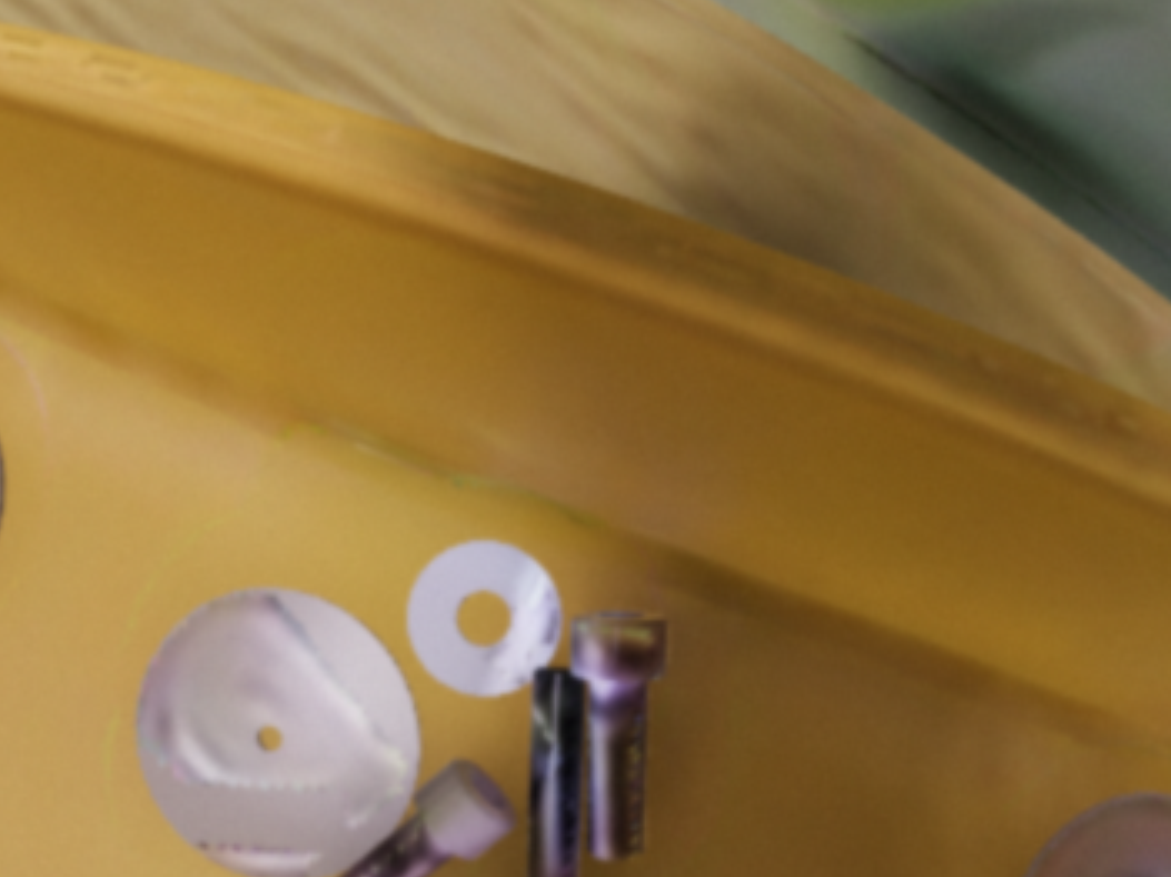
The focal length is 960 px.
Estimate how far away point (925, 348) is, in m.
0.046
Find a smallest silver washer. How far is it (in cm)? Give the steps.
Location: (498, 561)
Opposite edges: (483, 541), (483, 696)
Apparent span = 696 - 541 = 155 px
Real span: about 1.7 cm
Depth = focal length * real span / apparent span = 960 * 1.7 / 155 = 10.5 cm
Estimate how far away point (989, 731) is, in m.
0.101
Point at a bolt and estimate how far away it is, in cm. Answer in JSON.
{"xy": [555, 868], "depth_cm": 9.2}
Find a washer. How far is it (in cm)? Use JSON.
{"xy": [255, 788], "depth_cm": 9.7}
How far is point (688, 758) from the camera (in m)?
0.100
